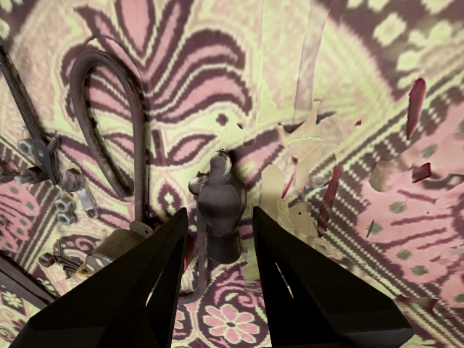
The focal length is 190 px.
I want to touch the surface at (x=24, y=99). How should I move, in my own frame? (Unit: inches)
5.6 inches left, 2.3 inches up, 2.6 inches forward

I want to touch the black divider compass. How should I move, in my own frame? (Unit: inches)
5.3 inches left, 0.9 inches up, 2.2 inches forward

I want to touch the surface at (x=119, y=152). How should I move, in my own frame? (Unit: inches)
3.0 inches left, 0.9 inches up, 1.8 inches forward

I want to touch the steel nut at (x=64, y=219). How should I move, in my own frame? (Unit: inches)
5.7 inches left, 1.6 inches down, 1.8 inches forward

I want to touch the surface at (x=344, y=135). How should I move, in my own frame? (Unit: inches)
2.9 inches right, 1.8 inches up, 0.5 inches forward

